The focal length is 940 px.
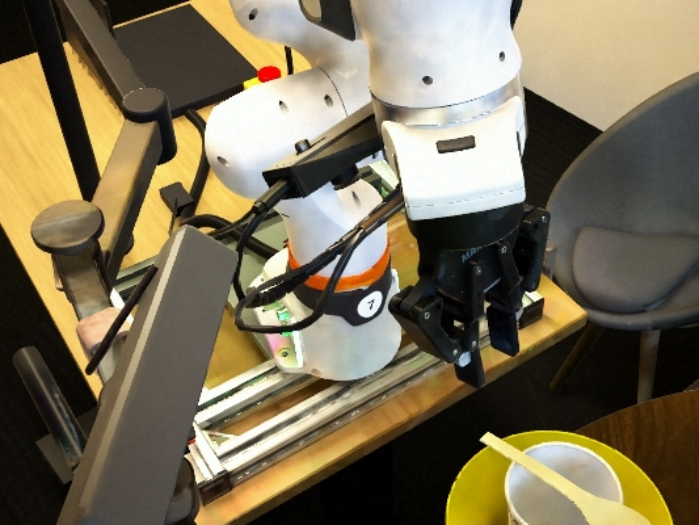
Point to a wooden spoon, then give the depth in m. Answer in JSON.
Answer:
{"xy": [592, 513], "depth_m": 0.666}

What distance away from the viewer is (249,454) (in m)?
1.078

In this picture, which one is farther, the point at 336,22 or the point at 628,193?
the point at 628,193

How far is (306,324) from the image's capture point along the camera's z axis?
545mm

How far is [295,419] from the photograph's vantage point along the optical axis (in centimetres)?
112.2

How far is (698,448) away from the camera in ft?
2.778

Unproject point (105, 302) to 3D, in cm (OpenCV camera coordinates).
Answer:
(-14.3, 2.3, 55.5)

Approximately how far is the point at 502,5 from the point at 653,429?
51.1cm

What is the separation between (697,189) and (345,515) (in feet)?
3.152

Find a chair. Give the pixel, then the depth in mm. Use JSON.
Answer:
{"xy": [627, 232], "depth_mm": 1893}

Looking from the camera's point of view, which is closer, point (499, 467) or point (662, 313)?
point (499, 467)

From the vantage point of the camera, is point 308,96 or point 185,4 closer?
point 308,96

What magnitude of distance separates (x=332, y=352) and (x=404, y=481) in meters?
1.015

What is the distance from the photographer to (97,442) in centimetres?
37.0

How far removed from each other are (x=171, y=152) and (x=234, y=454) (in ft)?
1.594

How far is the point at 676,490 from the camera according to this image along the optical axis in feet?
2.681

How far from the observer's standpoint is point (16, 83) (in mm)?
1689

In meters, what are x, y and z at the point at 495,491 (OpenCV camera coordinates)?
(0.123, 0.193, 0.791)

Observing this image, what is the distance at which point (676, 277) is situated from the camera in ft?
5.922
